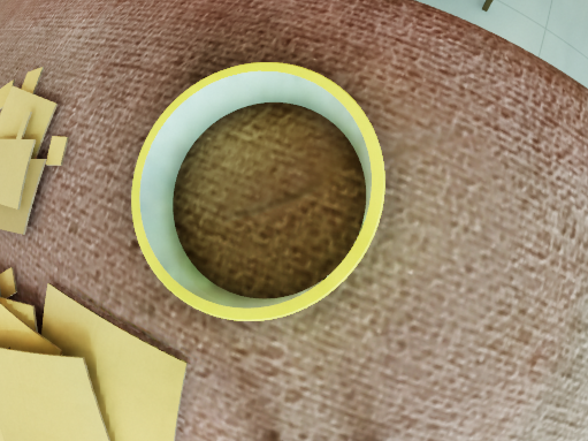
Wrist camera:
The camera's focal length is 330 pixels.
How far does the yellow cardboard rectangle near [7, 190] lie from the point of view of this shot?
Answer:
approx. 139mm
Estimate depth: the spot at pixel [508, 363].
Answer:
approx. 101mm
What's the camera's distance to the yellow tape roll near [149, 179]?
Answer:
approx. 110mm
how far away is the spot at pixel [391, 146] from the camera in this shot
Answer:
approx. 118mm
